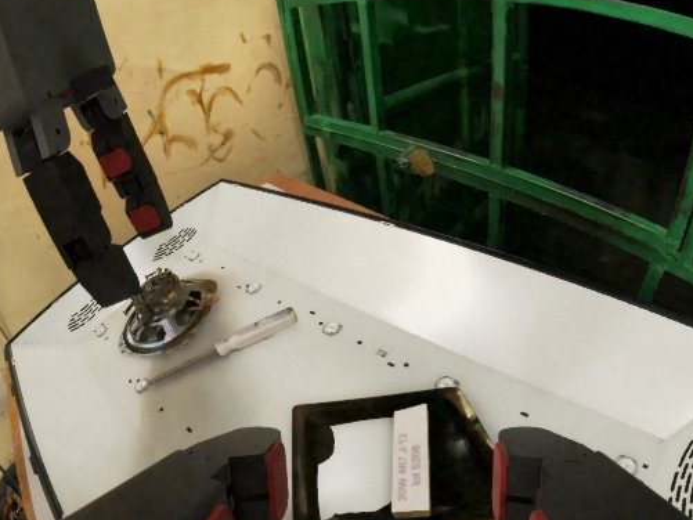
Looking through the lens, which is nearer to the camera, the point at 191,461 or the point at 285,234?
the point at 191,461

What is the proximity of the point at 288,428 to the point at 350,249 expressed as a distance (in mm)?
201

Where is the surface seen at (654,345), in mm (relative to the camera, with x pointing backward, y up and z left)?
(-241, -59, -229)

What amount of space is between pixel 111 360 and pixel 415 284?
13.44 inches

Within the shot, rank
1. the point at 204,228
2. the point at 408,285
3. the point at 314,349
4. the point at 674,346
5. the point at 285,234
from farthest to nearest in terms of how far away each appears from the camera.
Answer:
the point at 204,228 → the point at 285,234 → the point at 408,285 → the point at 314,349 → the point at 674,346

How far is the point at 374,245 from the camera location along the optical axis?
418mm

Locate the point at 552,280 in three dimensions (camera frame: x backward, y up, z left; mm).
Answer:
(-308, -14, -169)

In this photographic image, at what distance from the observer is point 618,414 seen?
0.230 meters

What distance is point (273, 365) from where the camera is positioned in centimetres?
34.3

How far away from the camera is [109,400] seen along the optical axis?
35.0 centimetres

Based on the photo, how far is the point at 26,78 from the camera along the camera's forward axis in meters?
0.223

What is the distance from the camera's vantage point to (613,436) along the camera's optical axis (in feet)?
0.721

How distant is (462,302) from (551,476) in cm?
23.8

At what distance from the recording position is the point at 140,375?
0.371m

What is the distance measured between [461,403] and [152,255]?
460 mm

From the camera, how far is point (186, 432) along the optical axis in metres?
0.306

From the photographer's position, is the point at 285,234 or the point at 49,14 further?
the point at 285,234
